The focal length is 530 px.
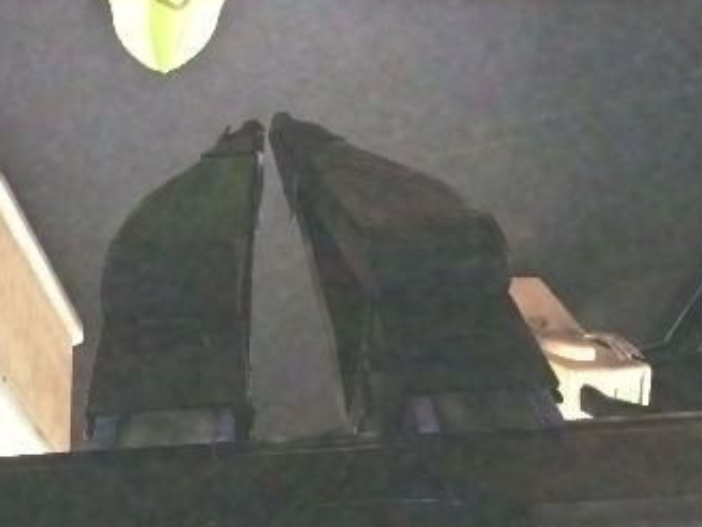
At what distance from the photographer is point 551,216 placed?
45.7cm

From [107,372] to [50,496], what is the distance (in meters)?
0.01

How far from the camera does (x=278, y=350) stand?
456 millimetres

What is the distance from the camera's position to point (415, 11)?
0.891ft

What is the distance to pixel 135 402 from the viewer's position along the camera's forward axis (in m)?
0.07

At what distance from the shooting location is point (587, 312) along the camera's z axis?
1.954 ft

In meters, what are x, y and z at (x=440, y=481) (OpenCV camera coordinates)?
(0.008, 0.022, 0.068)

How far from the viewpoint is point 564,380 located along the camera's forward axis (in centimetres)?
40.7

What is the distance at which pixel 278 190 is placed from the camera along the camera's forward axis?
328 millimetres

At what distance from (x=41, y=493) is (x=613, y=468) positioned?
6.3cm

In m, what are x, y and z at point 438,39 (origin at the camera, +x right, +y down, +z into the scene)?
(0.045, -0.127, 0.291)

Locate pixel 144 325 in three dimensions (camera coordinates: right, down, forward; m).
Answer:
(-0.030, 0.008, 0.075)

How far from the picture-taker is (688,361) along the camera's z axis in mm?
717

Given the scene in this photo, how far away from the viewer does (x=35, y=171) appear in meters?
0.25
